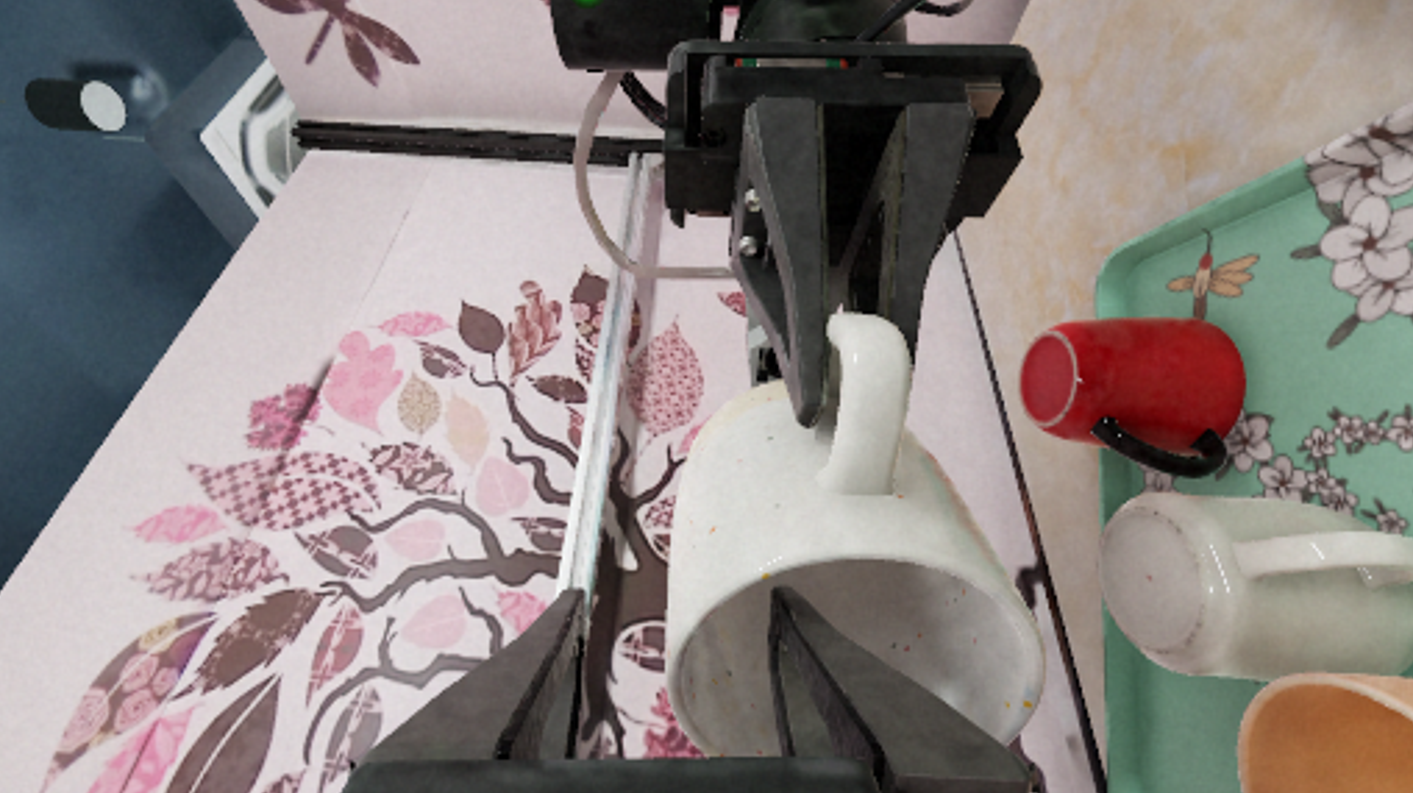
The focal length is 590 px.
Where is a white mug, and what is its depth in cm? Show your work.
Pixel: (1283, 616)
Endpoints: (1259, 681), (1269, 498)
Size in the image = sqrt((1269 - 1259)^2 + (681 - 498)^2) = 183 px
Actual size: about 8.3 cm
Depth = focal length * actual size / size in the image = 590 * 8.3 / 183 = 26.8 cm
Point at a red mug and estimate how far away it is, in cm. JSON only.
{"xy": [1066, 382], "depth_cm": 36.5}
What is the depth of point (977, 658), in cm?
15.8
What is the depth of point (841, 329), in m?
0.13
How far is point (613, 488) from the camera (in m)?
0.62
